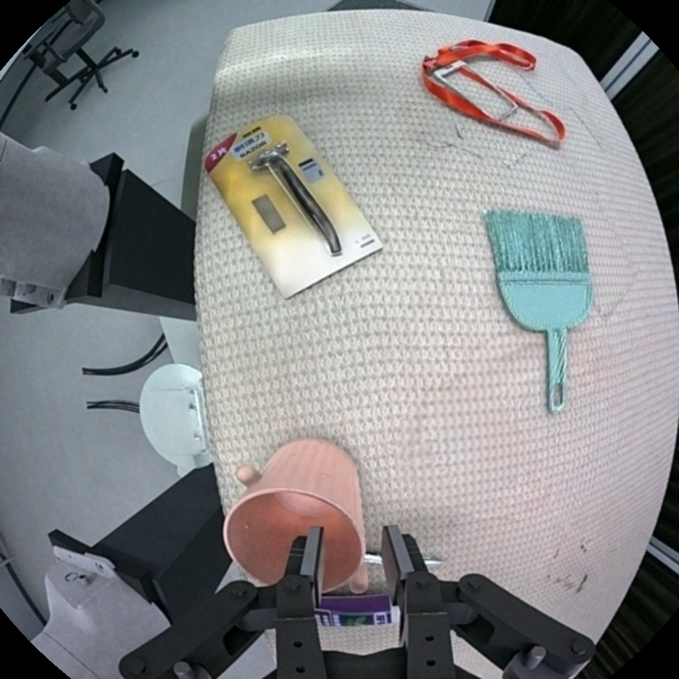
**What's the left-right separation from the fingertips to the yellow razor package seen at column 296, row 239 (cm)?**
It comes to 4.1 cm left.

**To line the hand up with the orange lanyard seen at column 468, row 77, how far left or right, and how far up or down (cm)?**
Correction is 14.0 cm right and 39.6 cm up.

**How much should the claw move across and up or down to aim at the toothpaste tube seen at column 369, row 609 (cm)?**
Adjust 2.1 cm right and 15.5 cm down.

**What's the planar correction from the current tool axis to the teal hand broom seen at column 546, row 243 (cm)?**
It's 18.6 cm right and 18.8 cm up.

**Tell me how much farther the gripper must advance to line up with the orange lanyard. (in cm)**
Still 10.8 cm.

